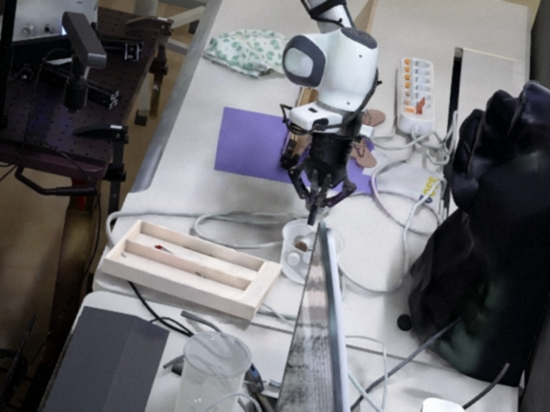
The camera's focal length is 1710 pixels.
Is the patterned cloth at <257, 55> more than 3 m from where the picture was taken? yes
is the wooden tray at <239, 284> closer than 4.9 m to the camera yes
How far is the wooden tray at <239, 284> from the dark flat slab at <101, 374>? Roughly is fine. 0.4 m
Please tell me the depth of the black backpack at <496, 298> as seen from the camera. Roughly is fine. 2.9 m
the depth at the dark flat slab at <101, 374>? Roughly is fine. 2.7 m
